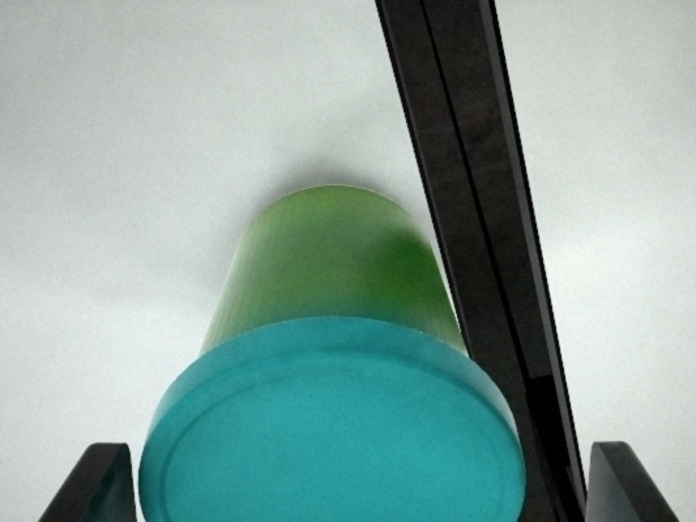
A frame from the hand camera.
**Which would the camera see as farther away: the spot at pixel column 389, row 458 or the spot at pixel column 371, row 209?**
spot at pixel column 371, row 209

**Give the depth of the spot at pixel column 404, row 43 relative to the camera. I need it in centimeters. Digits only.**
95.8

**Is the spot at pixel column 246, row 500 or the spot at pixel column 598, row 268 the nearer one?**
spot at pixel column 246, row 500

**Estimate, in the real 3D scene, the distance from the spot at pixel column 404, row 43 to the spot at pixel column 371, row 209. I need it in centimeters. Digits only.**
79.3

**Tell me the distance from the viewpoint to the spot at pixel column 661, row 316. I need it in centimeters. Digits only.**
22.5

